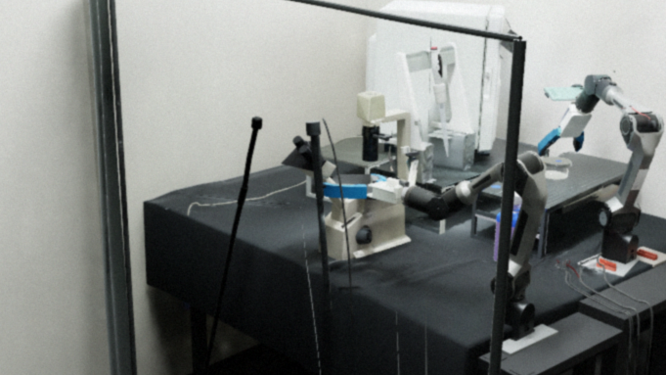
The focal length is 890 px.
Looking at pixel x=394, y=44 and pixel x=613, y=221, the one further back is pixel x=394, y=44.
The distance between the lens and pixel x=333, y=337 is 2.4 metres.
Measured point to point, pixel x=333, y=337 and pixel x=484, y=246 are 0.5 metres apart.
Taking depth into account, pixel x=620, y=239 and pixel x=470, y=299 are 0.5 metres apart.
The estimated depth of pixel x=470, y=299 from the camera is 2.3 metres.
